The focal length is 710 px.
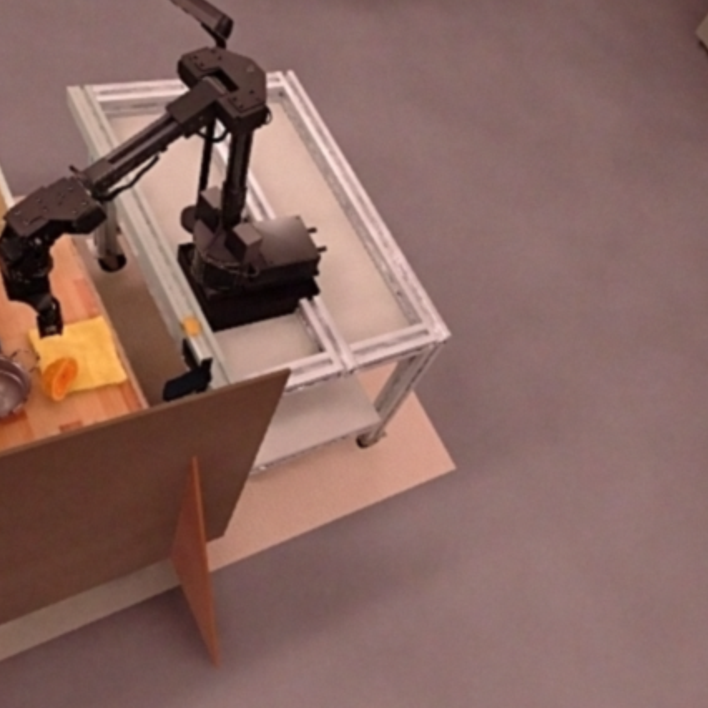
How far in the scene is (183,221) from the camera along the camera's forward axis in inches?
50.14

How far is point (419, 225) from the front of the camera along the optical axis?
211.5 cm

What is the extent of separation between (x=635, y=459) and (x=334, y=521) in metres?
0.88

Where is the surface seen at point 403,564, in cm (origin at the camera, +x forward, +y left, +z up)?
(155.0, -11.1, -46.8)

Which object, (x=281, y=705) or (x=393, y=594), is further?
(x=393, y=594)

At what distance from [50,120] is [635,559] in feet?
6.07

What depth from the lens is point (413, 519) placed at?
1614 mm

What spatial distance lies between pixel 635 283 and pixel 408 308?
125.2 centimetres

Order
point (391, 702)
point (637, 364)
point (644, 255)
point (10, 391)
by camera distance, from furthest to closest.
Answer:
point (644, 255)
point (637, 364)
point (391, 702)
point (10, 391)

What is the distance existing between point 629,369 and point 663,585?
0.64 m

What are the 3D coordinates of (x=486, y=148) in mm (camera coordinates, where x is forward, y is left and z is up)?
(2387, -442, 672)

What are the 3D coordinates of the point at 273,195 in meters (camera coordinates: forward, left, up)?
(1.380, 0.145, 0.292)

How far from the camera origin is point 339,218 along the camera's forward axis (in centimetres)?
139.6

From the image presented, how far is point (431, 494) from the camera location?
5.446 ft

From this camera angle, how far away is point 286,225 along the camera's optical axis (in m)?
1.20

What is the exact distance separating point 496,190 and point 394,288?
3.662 feet

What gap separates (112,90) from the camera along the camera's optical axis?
4.432 feet

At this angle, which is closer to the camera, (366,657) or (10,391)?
(10,391)

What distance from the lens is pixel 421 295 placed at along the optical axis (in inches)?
51.13

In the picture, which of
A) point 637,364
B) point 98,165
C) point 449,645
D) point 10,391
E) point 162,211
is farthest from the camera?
point 637,364

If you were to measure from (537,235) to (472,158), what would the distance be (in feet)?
1.10

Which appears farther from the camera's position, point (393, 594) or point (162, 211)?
point (393, 594)

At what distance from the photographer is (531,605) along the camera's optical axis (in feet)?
5.17
